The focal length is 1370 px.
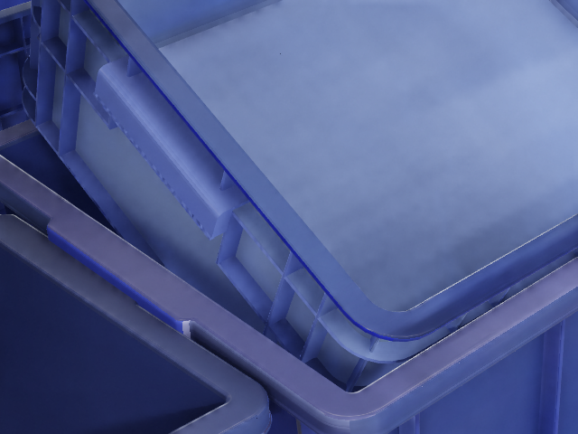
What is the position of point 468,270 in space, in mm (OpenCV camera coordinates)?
(111, 33, 842)

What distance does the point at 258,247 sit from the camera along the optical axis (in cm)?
68.9

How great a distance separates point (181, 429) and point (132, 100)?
0.18 m

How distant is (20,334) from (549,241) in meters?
0.30

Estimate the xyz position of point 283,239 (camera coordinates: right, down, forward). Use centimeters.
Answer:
(-0.3, 1.0, 64.0)

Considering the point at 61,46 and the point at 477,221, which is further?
the point at 477,221

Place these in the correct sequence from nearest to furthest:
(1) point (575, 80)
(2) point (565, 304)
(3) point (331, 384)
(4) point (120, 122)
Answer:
(3) point (331, 384)
(2) point (565, 304)
(4) point (120, 122)
(1) point (575, 80)

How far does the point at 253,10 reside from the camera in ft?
3.07

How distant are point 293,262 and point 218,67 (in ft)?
0.92

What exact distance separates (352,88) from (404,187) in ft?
0.28

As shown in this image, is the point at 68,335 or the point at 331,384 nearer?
the point at 331,384

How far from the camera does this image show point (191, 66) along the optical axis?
0.89m

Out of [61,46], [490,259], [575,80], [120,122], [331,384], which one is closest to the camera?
[331,384]

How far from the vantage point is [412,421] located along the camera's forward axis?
0.62 metres

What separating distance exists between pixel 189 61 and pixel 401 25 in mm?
162

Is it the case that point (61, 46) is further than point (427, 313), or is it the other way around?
point (61, 46)

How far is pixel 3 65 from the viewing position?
40.18 inches

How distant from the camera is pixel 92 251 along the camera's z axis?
0.72 meters

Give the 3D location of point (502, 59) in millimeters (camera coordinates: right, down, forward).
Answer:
(151, -111, 963)

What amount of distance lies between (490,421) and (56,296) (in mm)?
233

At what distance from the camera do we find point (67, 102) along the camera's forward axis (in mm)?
787

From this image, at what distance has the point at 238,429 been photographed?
595mm

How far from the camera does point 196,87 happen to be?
2.900 ft
